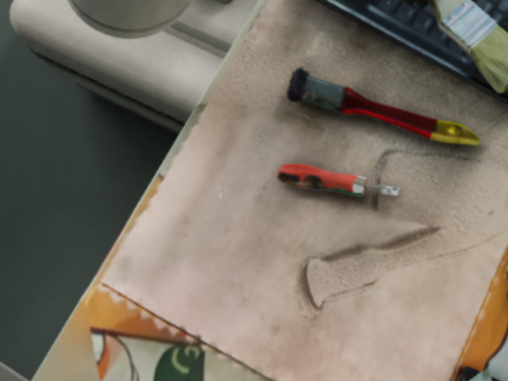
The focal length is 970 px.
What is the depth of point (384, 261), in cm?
81.4
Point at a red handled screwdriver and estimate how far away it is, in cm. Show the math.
Position in the image: (313, 178)
Edges: (279, 171), (400, 195)
Size in the image = sqrt((400 - 279)^2 + (195 - 171)^2) = 123 px
Real size ≈ 10.7 cm
Depth = focal length * real size / size in the image = 970 * 10.7 / 123 = 84.4 cm
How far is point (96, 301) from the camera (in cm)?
82.5
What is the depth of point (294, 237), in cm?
82.9
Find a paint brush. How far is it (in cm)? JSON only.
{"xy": [495, 41], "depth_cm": 80.7}
